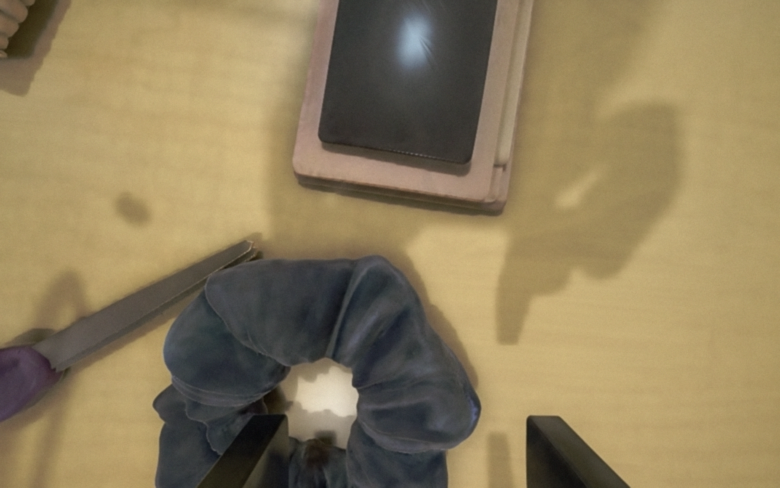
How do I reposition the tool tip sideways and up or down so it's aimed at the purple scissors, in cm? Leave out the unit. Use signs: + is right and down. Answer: -12.2, -0.8
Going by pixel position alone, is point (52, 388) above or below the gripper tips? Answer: above
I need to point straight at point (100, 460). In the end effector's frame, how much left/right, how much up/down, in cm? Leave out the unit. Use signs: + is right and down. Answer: -10.7, 2.8
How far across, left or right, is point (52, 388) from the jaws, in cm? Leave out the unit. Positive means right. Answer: -12.5
